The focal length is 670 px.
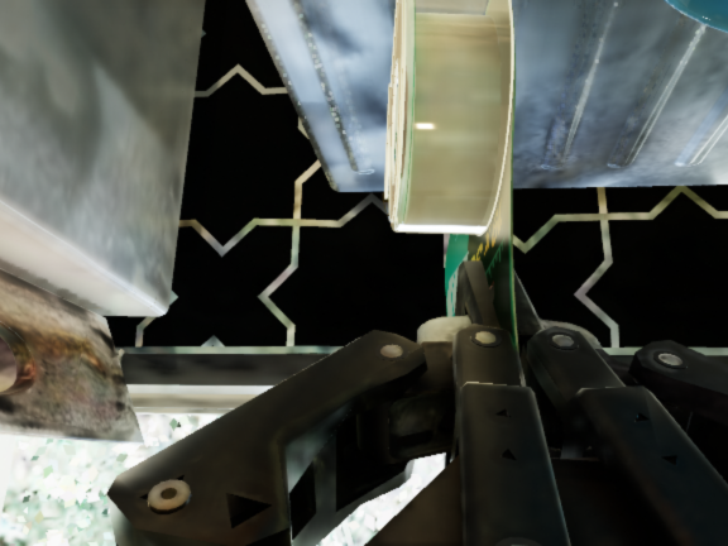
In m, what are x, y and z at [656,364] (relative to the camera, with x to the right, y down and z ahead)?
(0.053, 0.017, 0.119)

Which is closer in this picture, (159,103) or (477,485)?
(477,485)

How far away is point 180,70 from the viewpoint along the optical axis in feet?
1.306

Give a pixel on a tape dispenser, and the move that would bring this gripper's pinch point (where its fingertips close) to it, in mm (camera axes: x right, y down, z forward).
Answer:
(472, 95), offset (-7, -44, -31)

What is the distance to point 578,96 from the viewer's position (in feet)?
0.786

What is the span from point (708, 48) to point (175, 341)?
0.369 meters

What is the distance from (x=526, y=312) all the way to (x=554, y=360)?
0.076ft

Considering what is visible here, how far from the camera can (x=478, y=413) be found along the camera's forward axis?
0.315ft

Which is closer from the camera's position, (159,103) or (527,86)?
(527,86)

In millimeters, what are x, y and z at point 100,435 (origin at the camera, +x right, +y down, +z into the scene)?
(-127, 78, 325)

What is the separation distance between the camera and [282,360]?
44.8 cm

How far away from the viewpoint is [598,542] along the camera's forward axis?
0.277 feet

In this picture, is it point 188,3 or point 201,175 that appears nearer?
point 188,3

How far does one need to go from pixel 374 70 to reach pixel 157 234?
186mm

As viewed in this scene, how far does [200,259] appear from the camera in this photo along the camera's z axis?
0.479 m

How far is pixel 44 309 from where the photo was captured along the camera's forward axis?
31.0 centimetres

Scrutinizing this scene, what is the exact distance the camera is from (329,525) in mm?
114

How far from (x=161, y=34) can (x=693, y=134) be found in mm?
275
